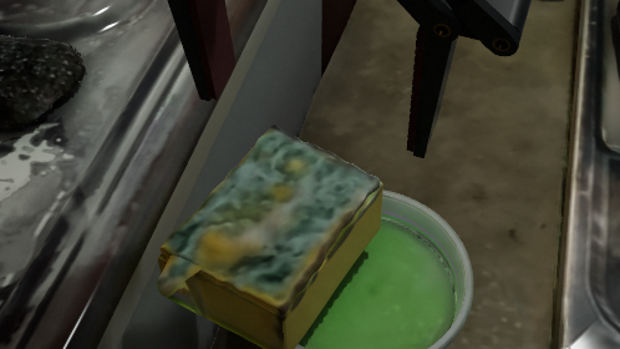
[request] Determine the distance from pixel [60, 282] to the dark grey scrubber located at [11, 95].
[reply] 13.6 centimetres.
[request] Give me the range from the camera to pixel [450, 274].
[reply] 45.9 centimetres.
[request] How far apart, point to point, are pixel [616, 117] and pixel [354, 181]?
[reply] 24.6 centimetres.
[request] How far is the dark grey scrubber located at [11, 95] from where the picture was taken?
[reply] 48.0 centimetres.
[request] I'd like the distance from the camera to pixel [374, 65].
[reply] 62.9 centimetres.
[request] distance camera pixel [616, 117]
[reply] 56.8 centimetres.
[request] Could you estimate how far pixel [281, 236] is from the camera?
[reply] 40.4 centimetres.
